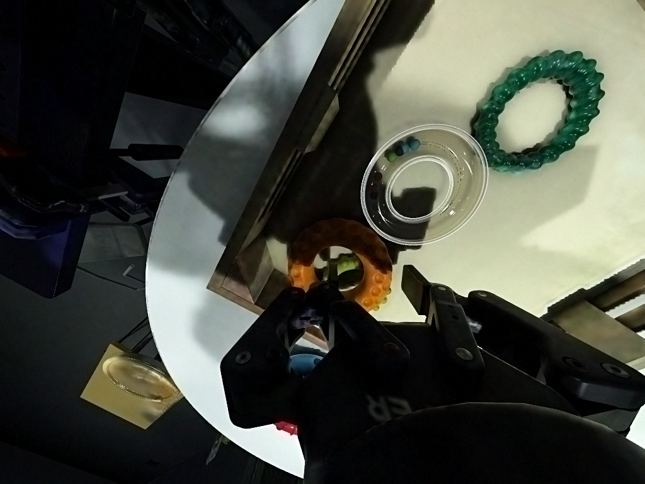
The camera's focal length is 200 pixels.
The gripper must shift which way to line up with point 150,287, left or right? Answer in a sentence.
To center on point 150,287, the arm must translate left.
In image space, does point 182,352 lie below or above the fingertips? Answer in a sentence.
In the picture, point 182,352 is below the fingertips.
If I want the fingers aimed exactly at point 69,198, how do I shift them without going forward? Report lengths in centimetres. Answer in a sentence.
The horizontal and vertical correction to target point 69,198 is 28.0 centimeters to the left and 5.6 centimeters up.
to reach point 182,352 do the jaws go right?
no
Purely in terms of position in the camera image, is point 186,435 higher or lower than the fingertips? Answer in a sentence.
Point 186,435 is lower in the camera image.
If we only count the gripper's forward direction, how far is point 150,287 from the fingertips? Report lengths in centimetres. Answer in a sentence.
Measured along the approach axis, the fingertips are short of point 150,287 by 4.2 centimeters.
